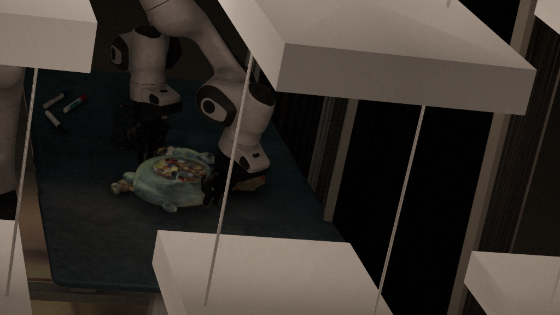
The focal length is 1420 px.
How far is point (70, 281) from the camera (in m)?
3.090
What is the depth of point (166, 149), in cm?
378.3
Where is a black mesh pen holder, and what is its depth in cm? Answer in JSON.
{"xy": [122, 145], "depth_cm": 385.1}
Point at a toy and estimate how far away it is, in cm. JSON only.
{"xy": [155, 173], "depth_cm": 346.7}
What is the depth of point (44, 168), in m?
3.622
